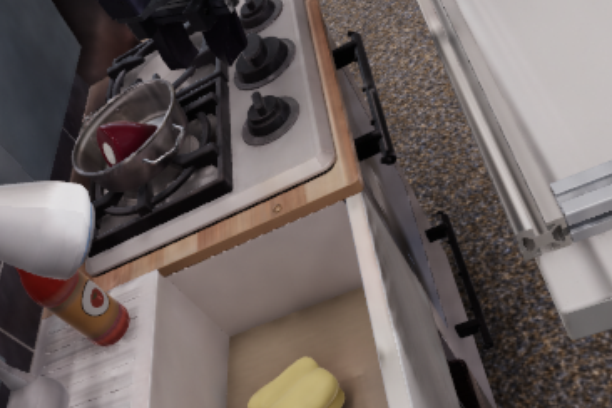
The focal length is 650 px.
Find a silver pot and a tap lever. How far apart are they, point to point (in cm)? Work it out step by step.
Silver pot: pixel (154, 111), depth ≈ 53.9 cm
Tap lever: pixel (47, 398), depth ≈ 37.8 cm
Offset across the image ≈ 21.1 cm
Depth offset = 53.9 − 37.8 = 16.1 cm
Total distance = √(offset across the image² + depth offset²) = √(21.1² + 16.1²) = 26.5 cm
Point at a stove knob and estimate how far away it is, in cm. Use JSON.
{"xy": [248, 62], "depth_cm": 52.5}
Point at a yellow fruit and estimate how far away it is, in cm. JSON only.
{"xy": [308, 385], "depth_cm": 41.9}
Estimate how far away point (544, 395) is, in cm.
81.4
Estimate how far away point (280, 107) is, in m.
0.475
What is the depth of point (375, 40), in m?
1.433
